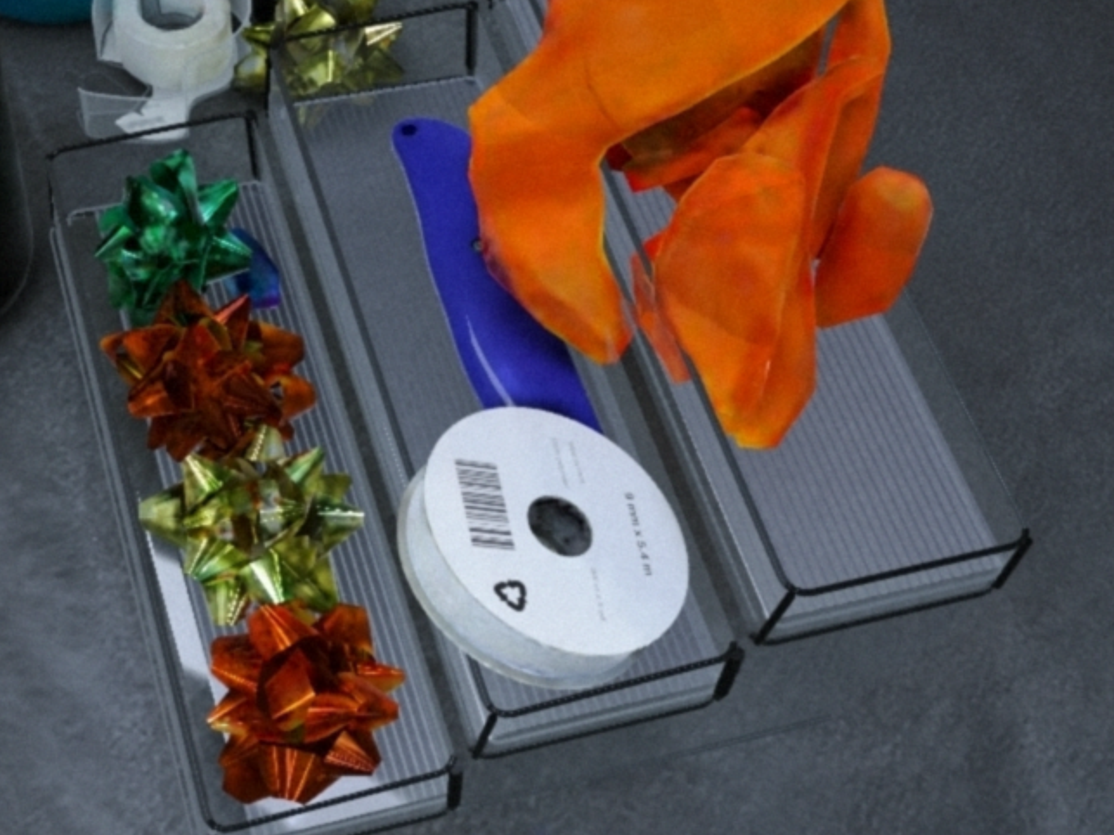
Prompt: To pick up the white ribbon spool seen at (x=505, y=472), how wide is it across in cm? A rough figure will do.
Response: 8 centimetres.

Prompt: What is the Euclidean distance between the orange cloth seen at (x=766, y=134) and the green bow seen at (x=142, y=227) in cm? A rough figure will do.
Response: 20 centimetres.

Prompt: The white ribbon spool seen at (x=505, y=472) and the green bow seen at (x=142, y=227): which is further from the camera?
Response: The green bow.

